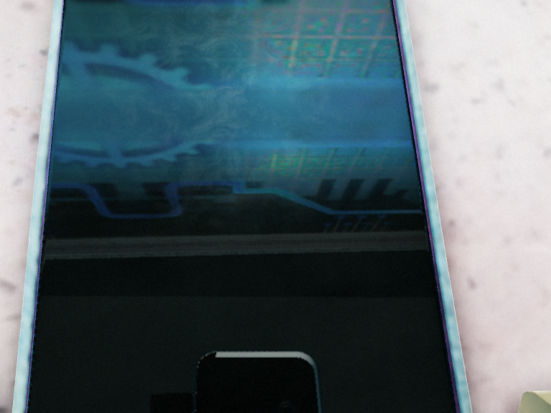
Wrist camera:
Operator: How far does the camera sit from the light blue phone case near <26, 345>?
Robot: 9.2 cm.
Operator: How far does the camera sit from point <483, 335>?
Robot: 10.9 cm.
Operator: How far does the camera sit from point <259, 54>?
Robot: 11.5 cm.
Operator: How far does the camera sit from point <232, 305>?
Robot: 9.7 cm.
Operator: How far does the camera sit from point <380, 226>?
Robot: 10.4 cm.
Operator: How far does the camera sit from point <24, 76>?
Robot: 12.1 cm.
